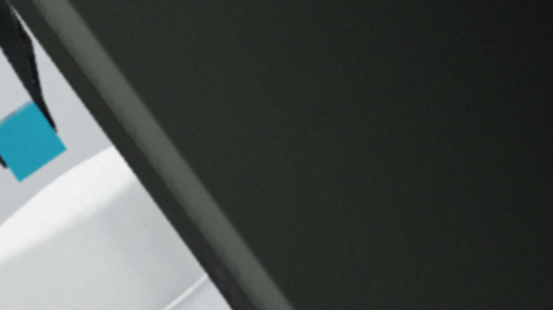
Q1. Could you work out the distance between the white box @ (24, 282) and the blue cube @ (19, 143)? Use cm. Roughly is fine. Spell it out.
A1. fourteen centimetres

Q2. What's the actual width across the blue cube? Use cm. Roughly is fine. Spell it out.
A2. four centimetres

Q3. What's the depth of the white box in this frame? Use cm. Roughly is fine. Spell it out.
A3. two hundred twenty-nine centimetres

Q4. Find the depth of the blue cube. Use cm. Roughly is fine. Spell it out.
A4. two hundred nineteen centimetres

